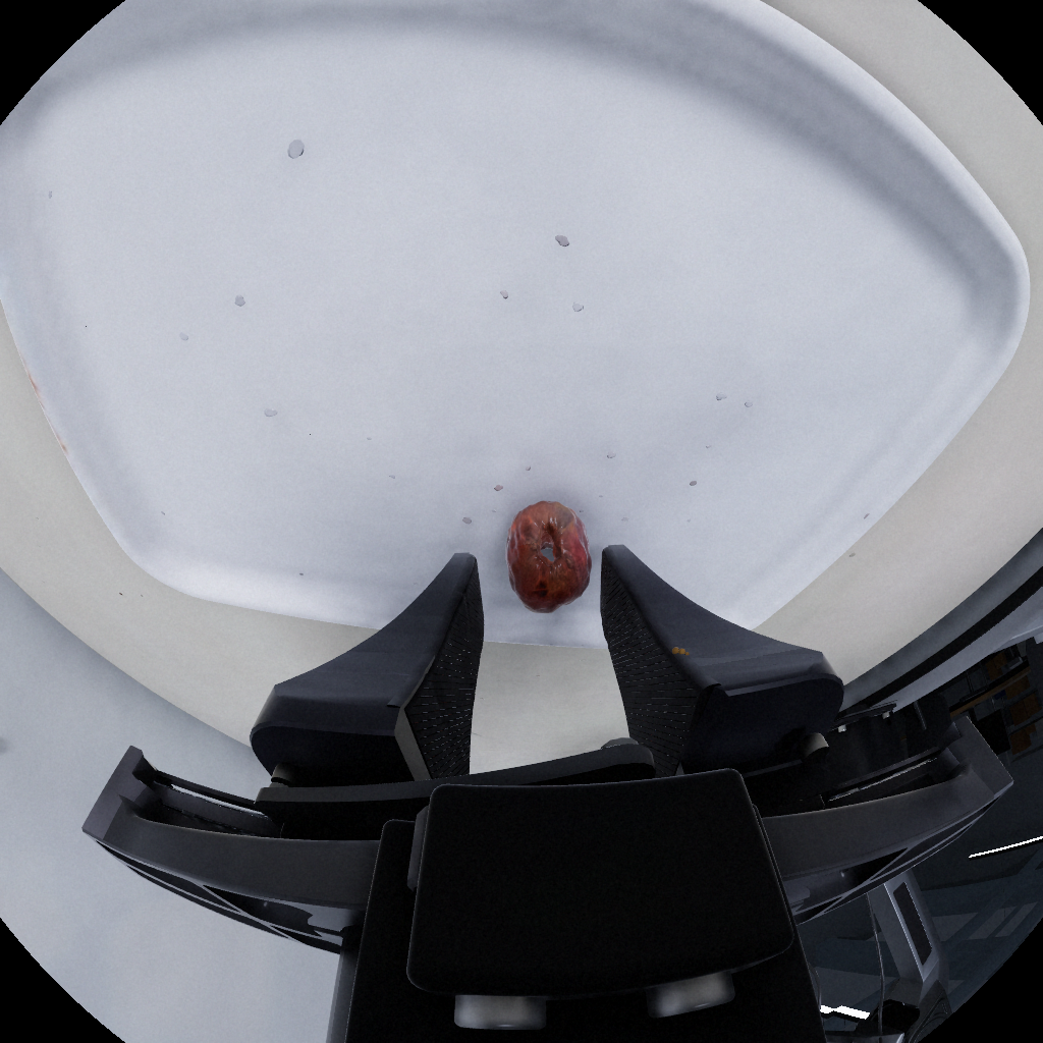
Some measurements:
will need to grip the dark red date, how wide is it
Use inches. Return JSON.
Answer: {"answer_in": 0.8}
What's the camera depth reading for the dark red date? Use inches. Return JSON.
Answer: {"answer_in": 4.3}
